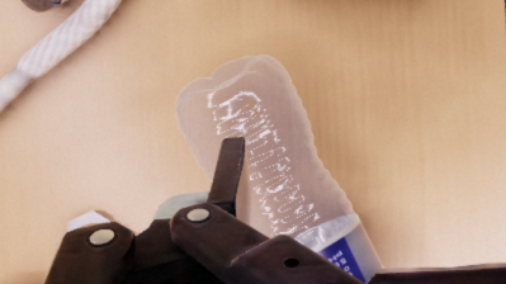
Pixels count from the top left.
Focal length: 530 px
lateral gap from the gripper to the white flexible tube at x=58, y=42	Left 17 centimeters.
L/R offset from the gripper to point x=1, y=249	Left 22 centimeters.
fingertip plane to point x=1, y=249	15 centimeters.
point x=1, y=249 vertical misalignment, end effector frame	Down 15 centimeters.
